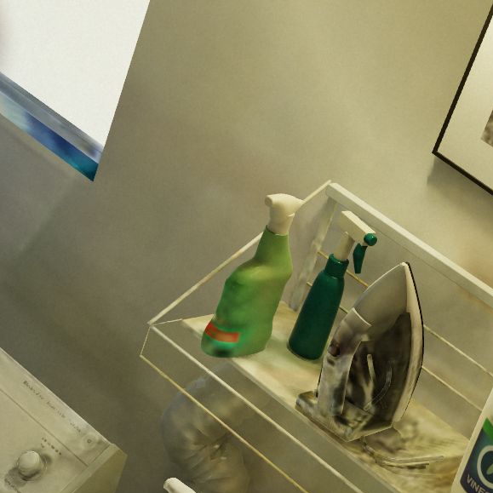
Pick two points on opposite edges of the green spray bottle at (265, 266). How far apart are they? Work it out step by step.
Actual size ≈ 24.7 cm
Edges: (227, 357), (296, 197)
Size in the image = √((296 − 227)² + (357 − 197)²) = 174 px
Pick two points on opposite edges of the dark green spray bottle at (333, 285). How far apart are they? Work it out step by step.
Actual size ≈ 22.3 cm
Edges: (304, 358), (361, 220)
Size in the image = √((361 − 304)² + (358 − 220)²) = 149 px
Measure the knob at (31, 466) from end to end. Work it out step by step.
Actual size ≈ 4.1 cm
Edges: (31, 451), (31, 480)
Size in the image = 480 − 451 = 29 px
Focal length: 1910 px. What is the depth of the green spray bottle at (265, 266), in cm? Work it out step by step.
Distance from the camera = focal length × actual size ÷ size in the image = 1910 × 24.7 ÷ 174 = 271.1 cm
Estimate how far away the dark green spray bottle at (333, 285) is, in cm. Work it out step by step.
Distance from the camera = focal length × actual size ÷ size in the image = 1910 × 22.3 ÷ 149 = 285.9 cm
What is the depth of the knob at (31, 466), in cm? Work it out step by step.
Distance from the camera = focal length × actual size ÷ size in the image = 1910 × 4.1 ÷ 29 = 270.0 cm
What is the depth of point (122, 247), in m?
3.106
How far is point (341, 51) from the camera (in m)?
2.764
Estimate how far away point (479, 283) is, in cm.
262.2
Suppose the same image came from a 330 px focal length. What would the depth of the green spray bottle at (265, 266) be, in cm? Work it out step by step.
Distance from the camera = focal length × actual size ÷ size in the image = 330 × 24.7 ÷ 174 = 46.8 cm
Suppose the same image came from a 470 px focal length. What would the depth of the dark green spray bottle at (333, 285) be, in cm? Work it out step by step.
Distance from the camera = focal length × actual size ÷ size in the image = 470 × 22.3 ÷ 149 = 70.3 cm
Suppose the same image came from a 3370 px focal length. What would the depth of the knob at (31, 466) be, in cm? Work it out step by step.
Distance from the camera = focal length × actual size ÷ size in the image = 3370 × 4.1 ÷ 29 = 476.4 cm
